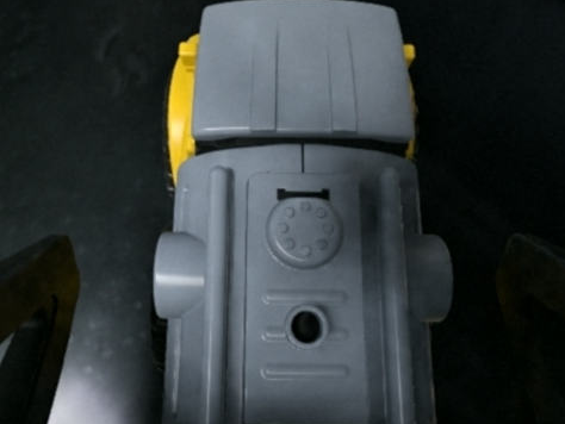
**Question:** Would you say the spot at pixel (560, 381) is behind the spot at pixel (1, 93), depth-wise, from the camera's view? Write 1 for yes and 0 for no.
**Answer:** 0

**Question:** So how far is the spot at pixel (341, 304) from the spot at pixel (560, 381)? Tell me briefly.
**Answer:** Roughly 4.4 cm in a straight line.

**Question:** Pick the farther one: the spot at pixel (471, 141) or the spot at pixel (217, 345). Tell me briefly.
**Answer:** Probably the spot at pixel (471, 141).

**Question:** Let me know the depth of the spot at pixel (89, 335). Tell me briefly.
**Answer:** Looks like 13.9 cm.

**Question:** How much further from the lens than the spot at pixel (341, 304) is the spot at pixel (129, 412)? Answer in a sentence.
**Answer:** My estimate is 5.7 cm.

